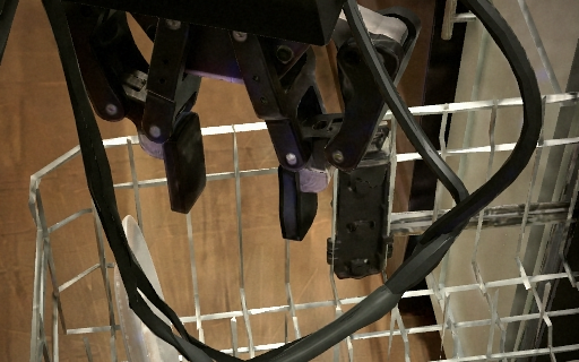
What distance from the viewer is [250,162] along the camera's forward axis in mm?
2076

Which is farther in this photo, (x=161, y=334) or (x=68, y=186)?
(x=68, y=186)

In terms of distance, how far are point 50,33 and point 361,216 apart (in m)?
1.306

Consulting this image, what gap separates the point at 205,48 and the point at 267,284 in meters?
1.448

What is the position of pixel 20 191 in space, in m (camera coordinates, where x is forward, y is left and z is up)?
(2.016, 0.417, -0.017)

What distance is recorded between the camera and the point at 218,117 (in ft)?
7.043

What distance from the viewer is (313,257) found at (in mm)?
1942

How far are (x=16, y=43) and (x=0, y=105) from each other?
0.159m

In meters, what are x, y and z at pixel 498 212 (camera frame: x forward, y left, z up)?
(1.149, -0.185, -0.028)

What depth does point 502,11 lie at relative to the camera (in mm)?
1310

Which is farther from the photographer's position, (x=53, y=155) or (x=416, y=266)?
(x=53, y=155)

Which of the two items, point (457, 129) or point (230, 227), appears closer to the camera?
point (457, 129)

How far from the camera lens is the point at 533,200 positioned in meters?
1.252

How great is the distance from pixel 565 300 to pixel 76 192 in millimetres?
944

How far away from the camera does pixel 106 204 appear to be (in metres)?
0.343

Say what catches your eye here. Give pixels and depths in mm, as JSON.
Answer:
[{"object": "dishwasher rack", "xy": [356, 188], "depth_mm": 1076}]

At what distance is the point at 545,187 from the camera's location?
4.020 feet

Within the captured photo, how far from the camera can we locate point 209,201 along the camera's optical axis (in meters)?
2.014
